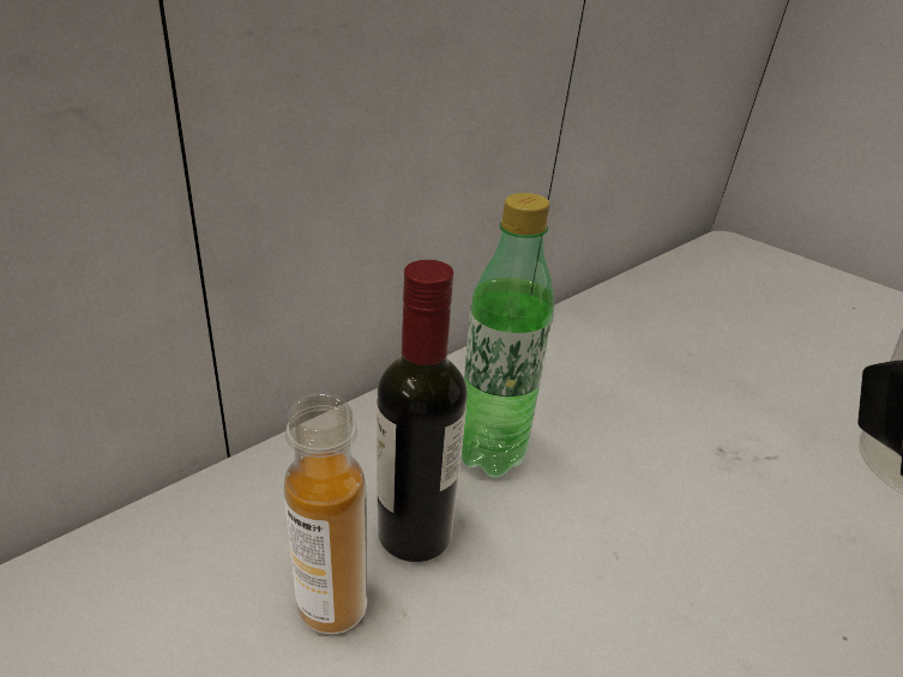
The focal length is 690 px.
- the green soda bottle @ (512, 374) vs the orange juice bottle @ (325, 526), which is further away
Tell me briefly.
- That would be the green soda bottle.
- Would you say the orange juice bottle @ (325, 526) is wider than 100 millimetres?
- no
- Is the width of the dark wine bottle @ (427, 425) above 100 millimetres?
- no
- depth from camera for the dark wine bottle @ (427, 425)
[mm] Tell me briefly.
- Roughly 440 millimetres from the viewpoint.
